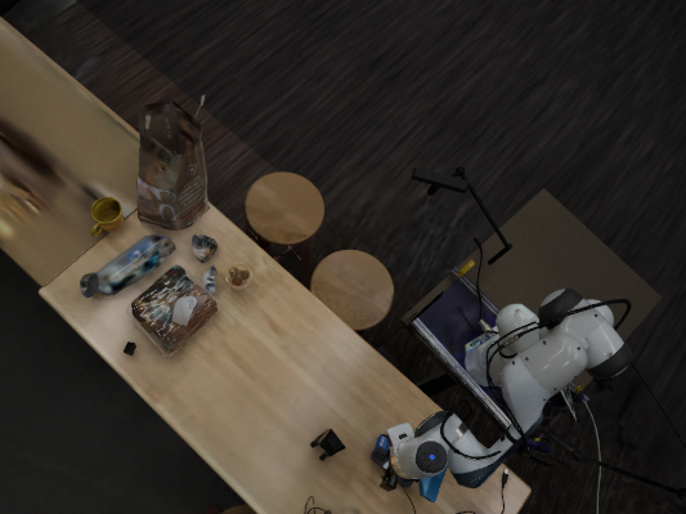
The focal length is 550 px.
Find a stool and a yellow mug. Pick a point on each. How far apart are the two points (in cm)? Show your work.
Stool: at (283, 213), depth ≈ 225.9 cm
Yellow mug: at (113, 219), depth ≈ 179.4 cm
Gap in the image plane ≈ 54.9 cm
Depth gap = 225.9 - 179.4 = 46.5 cm
Straight-line distance = √(gap in the image plane² + depth gap²) = √(54.9² + 46.5²) = 71.9 cm
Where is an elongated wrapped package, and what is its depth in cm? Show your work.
Location: (156, 245)
Edges: (83, 295), (171, 239)
Size in the image = √((171 - 83)² + (295 - 239)²) = 104 px
Physical size ≈ 30.6 cm
Distance = focal length · physical size / size in the image = 550 · 30.6 / 104 = 161.8 cm
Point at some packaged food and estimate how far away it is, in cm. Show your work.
Location: (182, 298)
Edges: (145, 334), (216, 269)
Size in the image = √((216 - 145)² + (334 - 269)²) = 96 px
Physical size ≈ 28.4 cm
Distance = focal length · physical size / size in the image = 550 · 28.4 / 96 = 162.7 cm
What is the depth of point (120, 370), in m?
1.63
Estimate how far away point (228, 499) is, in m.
2.42
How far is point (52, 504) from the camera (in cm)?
233.1
